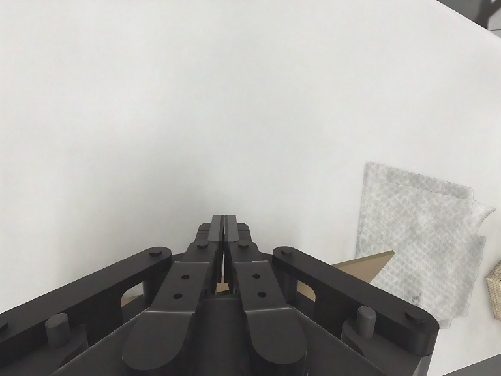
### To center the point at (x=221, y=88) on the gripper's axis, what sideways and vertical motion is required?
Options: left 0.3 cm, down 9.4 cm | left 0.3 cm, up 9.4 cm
left 0.3 cm, up 9.4 cm

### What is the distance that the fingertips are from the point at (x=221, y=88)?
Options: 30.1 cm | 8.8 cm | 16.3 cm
16.3 cm

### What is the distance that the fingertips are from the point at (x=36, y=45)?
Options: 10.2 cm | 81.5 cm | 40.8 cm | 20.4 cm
20.4 cm

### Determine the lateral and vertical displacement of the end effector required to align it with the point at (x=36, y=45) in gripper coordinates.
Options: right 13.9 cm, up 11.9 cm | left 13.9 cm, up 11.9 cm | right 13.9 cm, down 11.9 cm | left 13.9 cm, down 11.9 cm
left 13.9 cm, up 11.9 cm

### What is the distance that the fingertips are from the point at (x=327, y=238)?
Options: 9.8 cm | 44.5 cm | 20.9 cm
20.9 cm

